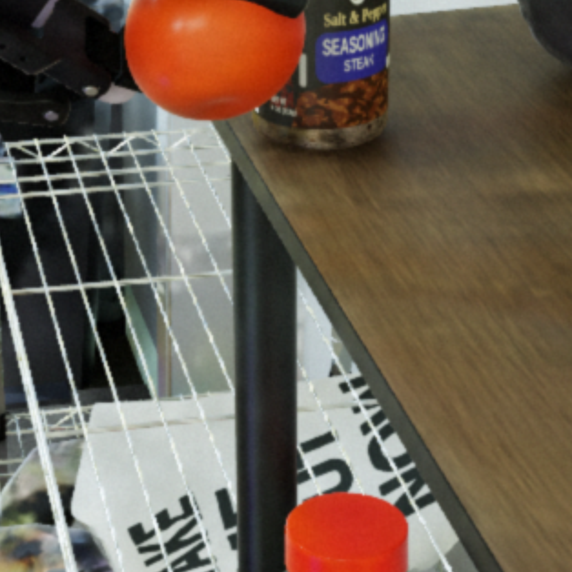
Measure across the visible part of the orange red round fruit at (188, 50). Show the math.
True size ≈ 5.5 cm
Edges: (124, 35), (291, 76)
Size in pixels = sqrt((291 - 124)^2 + (76 - 35)^2) = 172 px
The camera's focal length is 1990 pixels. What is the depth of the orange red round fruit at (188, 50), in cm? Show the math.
Depth = focal length * true size / size in pixels = 1990 * 5.5 / 172 = 63.6 cm
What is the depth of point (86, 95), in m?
0.644
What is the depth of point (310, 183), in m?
0.731
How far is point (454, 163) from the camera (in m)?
0.744
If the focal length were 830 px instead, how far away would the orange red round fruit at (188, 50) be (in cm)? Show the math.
Depth = focal length * true size / size in pixels = 830 * 5.5 / 172 = 26.5 cm
